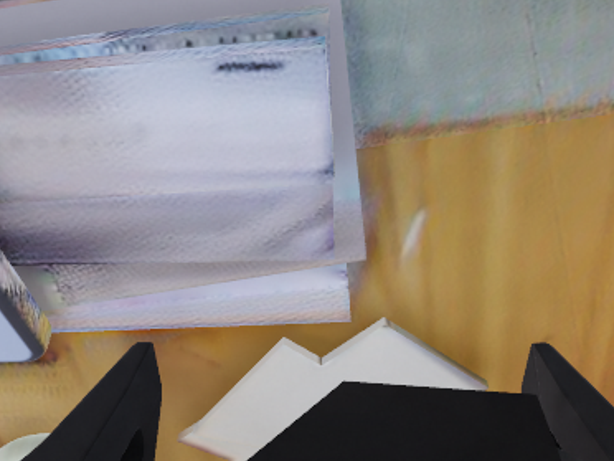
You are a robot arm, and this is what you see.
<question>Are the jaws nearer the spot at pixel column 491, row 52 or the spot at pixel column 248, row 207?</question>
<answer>The spot at pixel column 248, row 207.</answer>
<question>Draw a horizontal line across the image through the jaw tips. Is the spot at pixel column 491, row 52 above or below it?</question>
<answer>Above.</answer>
